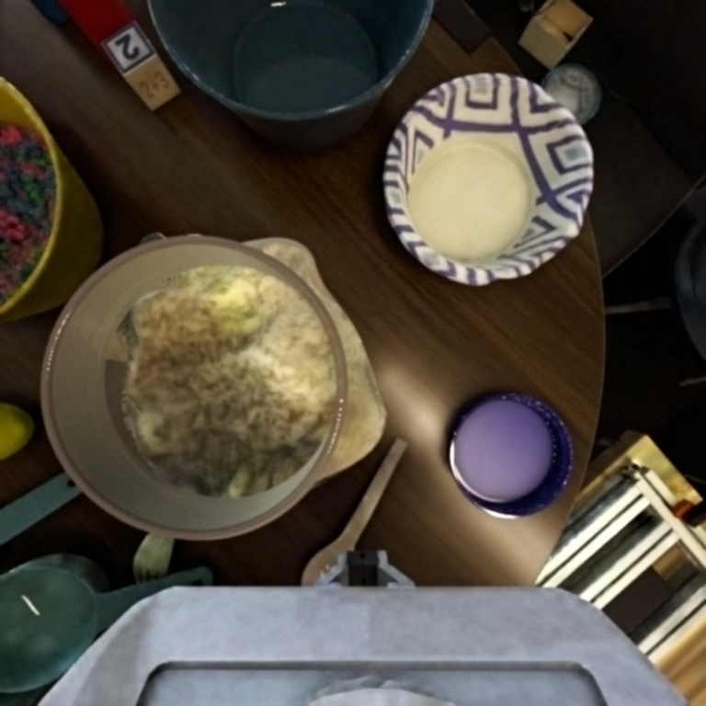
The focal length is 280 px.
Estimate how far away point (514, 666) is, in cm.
9.5
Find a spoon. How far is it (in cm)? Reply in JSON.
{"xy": [330, 552], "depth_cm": 22.7}
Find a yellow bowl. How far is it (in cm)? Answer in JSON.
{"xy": [62, 275], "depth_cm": 19.1}
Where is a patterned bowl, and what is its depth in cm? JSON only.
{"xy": [507, 142], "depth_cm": 22.6}
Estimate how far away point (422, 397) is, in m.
0.233
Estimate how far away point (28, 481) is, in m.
0.231
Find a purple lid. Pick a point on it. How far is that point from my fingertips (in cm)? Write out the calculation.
Where the fingertips would meet: pixel (361, 560), depth ≈ 17.9 cm
Purple lid: pixel (495, 438), depth ≈ 23.0 cm
Forward = object depth - fingertip depth = 23.0 - 17.9 = 5.1 cm
Right of the fingertips ≈ 11.2 cm
Down from the fingertips ≈ -6.3 cm
Total distance = √(forward² + right² + down²) = √(5.1² + 11.2² + (-6.3)²) = 13.8 cm
